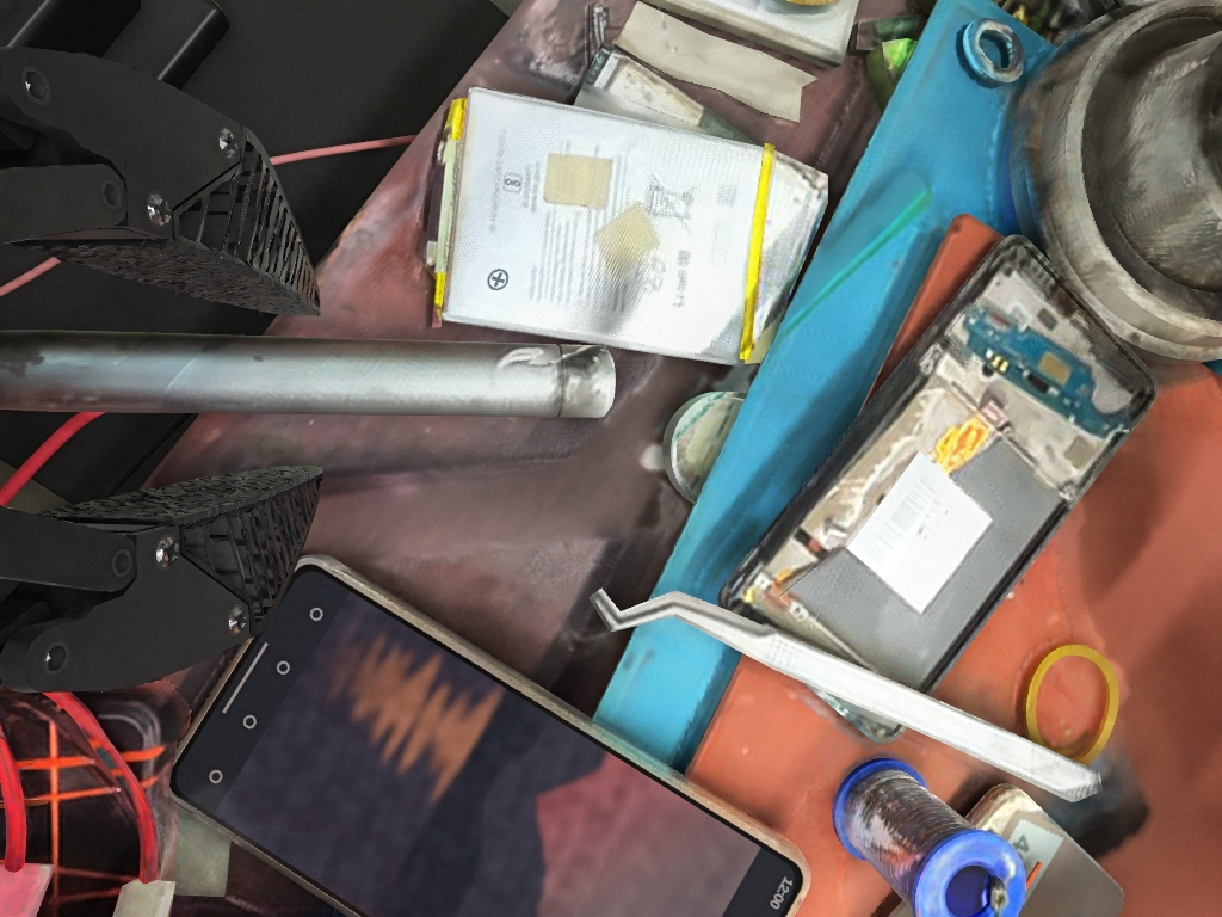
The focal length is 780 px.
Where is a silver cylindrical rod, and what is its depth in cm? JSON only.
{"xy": [452, 381], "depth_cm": 21.8}
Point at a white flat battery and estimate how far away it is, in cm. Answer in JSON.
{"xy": [671, 259], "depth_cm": 23.6}
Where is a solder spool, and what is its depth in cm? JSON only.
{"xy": [960, 855], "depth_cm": 19.2}
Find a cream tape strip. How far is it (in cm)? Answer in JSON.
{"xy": [734, 73], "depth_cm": 24.7}
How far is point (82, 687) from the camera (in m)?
0.105
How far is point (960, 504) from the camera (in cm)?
22.9
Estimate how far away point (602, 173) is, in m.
0.230
